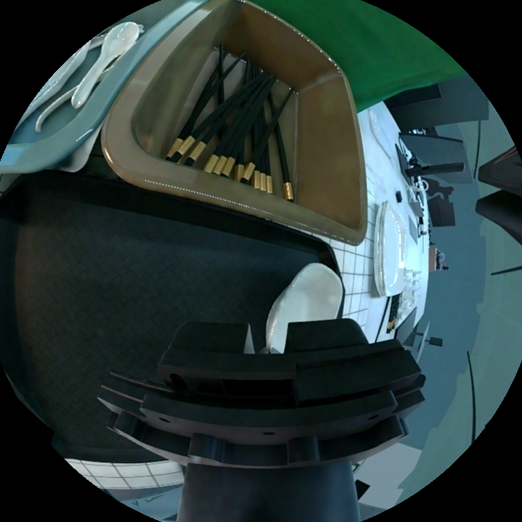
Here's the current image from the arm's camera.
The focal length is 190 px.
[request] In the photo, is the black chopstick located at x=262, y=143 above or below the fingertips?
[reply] above
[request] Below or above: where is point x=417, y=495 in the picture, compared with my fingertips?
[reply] below
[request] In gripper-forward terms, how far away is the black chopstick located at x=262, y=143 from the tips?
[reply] 116 millimeters
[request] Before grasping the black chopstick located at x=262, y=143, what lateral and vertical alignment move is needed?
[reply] left by 7 millimeters and up by 173 millimeters
